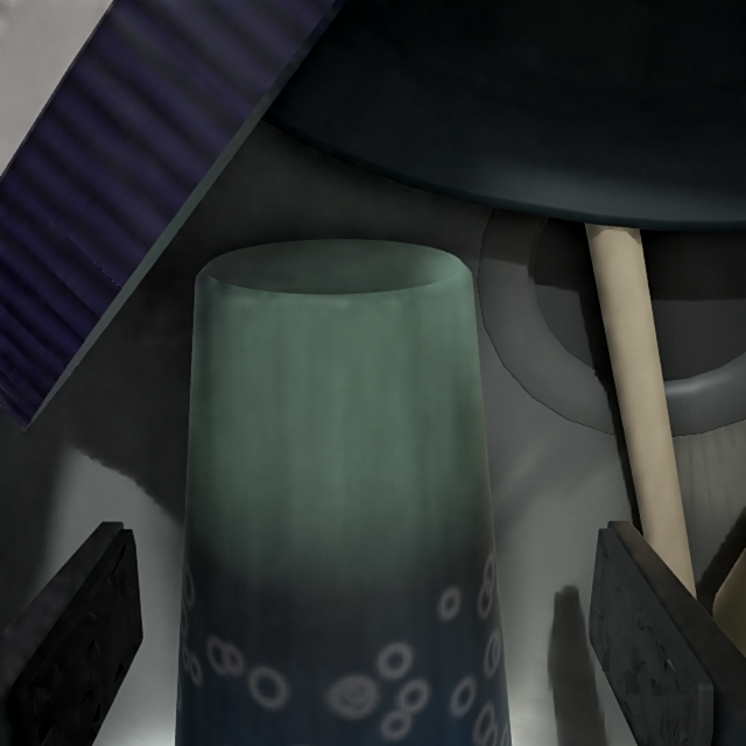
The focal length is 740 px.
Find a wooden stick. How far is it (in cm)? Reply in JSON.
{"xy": [633, 308], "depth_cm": 15.9}
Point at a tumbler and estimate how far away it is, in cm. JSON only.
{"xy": [296, 347], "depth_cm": 12.3}
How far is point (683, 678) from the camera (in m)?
0.098
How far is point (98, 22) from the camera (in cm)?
9.6
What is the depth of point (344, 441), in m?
0.126
